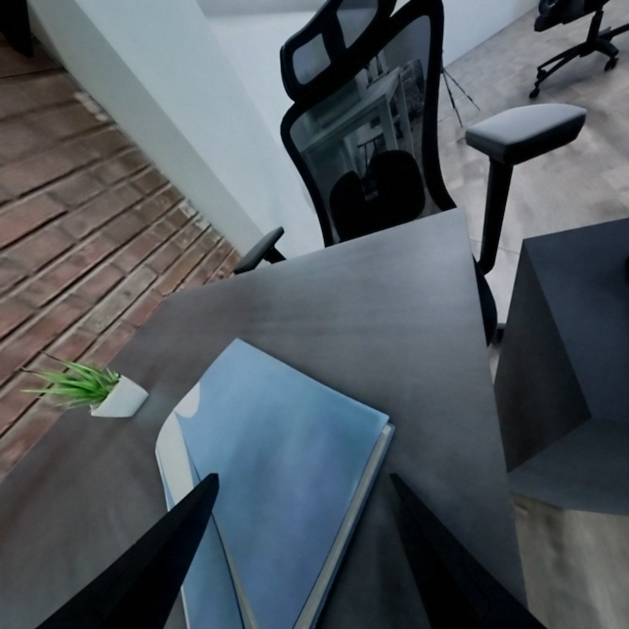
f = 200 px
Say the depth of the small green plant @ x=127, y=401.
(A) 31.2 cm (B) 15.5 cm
A
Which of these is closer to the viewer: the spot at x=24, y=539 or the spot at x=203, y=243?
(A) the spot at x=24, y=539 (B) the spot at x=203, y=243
A
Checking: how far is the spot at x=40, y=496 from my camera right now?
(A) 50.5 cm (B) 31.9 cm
B
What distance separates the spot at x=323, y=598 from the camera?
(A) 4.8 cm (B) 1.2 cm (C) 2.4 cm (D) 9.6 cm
D
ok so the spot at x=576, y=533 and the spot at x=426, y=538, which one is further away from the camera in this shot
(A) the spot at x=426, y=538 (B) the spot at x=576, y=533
B
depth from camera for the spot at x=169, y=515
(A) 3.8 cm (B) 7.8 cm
B
